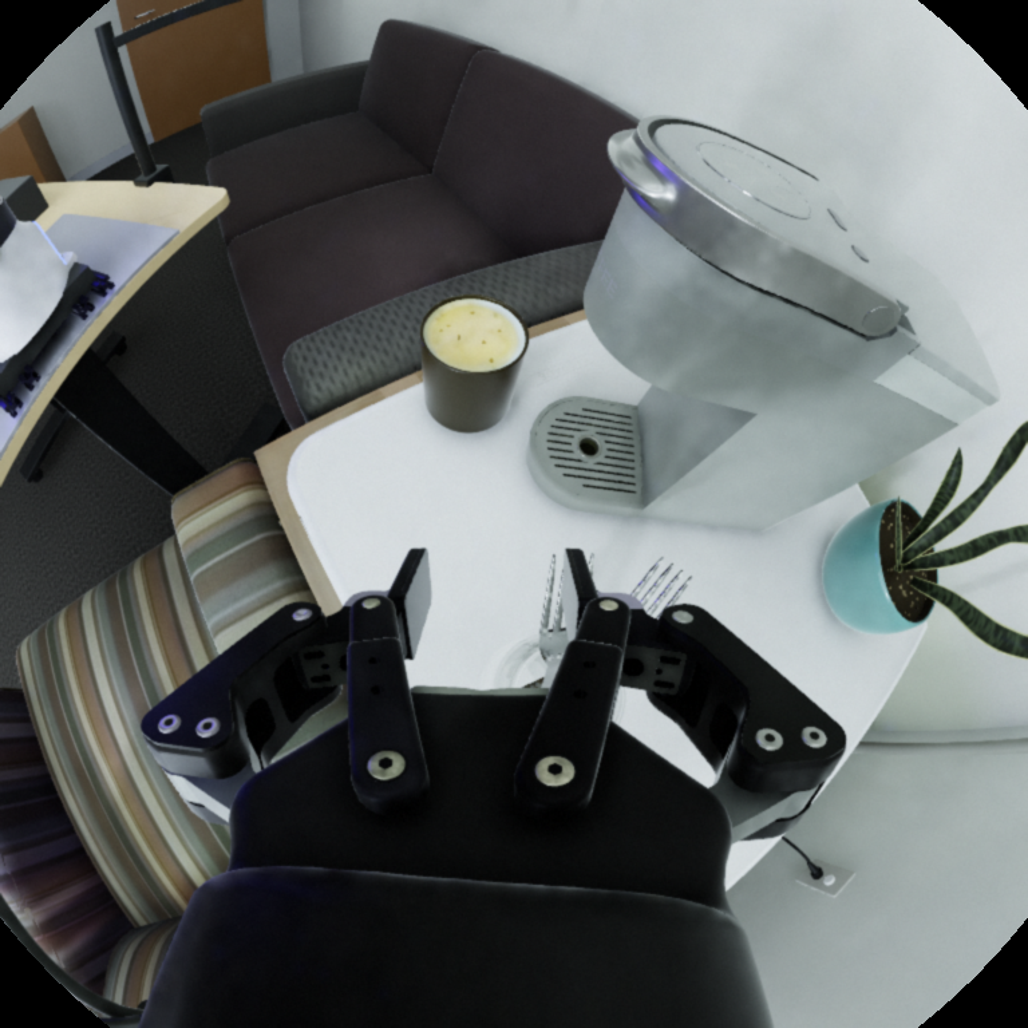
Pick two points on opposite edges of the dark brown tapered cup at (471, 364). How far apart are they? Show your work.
True size ≈ 8.0 cm
Edges: (421, 364), (521, 364)
Apparent size = 521 - 421 = 100 px
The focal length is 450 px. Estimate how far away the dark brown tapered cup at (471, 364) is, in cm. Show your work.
Depth = focal length × true size / apparent size = 450 × 8.0 / 100 = 36.0 cm
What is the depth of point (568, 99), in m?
0.571
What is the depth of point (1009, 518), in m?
0.392
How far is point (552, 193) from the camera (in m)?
0.692
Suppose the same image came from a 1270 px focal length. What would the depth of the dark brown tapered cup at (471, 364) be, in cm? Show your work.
Depth = focal length × true size / apparent size = 1270 × 8.0 / 100 = 101.6 cm
